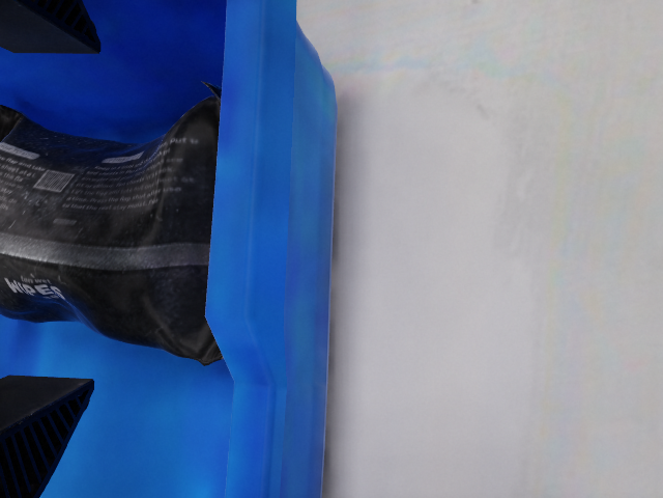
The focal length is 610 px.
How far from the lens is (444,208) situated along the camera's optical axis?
0.595 ft

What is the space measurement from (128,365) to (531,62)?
17.6cm

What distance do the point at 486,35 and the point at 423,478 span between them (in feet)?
0.43

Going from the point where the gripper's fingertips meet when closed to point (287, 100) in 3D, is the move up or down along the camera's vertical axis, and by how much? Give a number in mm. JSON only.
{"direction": "up", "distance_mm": 21}

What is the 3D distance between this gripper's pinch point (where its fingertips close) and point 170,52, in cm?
6.2

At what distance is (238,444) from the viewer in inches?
4.66

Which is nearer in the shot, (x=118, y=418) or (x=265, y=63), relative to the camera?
(x=265, y=63)

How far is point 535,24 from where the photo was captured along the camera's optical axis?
0.18 m

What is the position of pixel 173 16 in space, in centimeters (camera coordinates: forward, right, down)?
(18.7, -4.9, -7.2)

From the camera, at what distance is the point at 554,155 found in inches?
6.61

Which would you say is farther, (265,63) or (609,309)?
(609,309)

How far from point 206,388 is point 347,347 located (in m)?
0.06

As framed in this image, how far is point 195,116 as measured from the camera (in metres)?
0.20

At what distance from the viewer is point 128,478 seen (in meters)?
0.22

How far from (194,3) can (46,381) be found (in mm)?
117

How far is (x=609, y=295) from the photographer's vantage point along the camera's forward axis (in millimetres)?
154

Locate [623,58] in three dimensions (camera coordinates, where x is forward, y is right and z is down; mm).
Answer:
(164, 79, -51)

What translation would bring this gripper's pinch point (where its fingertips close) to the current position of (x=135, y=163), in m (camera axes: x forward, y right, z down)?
(0.016, 0.010, -0.020)

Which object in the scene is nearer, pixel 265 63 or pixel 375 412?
pixel 265 63

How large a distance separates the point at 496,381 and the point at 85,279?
0.12m

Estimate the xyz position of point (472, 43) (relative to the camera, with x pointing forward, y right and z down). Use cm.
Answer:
(18.7, 4.4, -6.4)

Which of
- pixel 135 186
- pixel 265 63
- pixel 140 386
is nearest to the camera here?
pixel 265 63

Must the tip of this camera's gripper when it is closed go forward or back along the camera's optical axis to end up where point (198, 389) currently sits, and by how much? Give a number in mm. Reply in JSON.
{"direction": "forward", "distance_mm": 20}

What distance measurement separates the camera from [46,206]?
20.4 cm

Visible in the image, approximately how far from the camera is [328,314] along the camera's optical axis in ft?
0.61

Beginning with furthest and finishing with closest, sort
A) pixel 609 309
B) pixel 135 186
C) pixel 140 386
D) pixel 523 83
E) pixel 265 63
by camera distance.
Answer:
pixel 140 386 → pixel 135 186 → pixel 523 83 → pixel 609 309 → pixel 265 63
